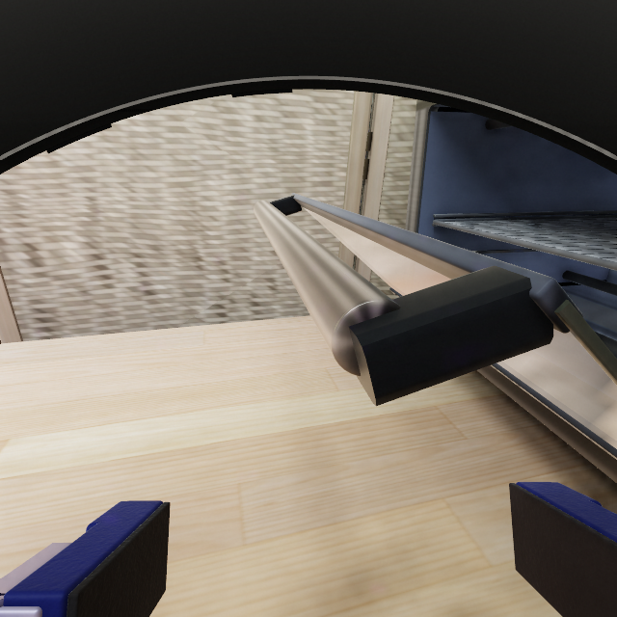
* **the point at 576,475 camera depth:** 20.1 cm.
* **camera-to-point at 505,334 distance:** 6.8 cm.
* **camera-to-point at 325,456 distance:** 21.5 cm.
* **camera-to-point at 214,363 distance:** 31.9 cm.
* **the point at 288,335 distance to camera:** 37.6 cm.
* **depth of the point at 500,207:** 35.4 cm.
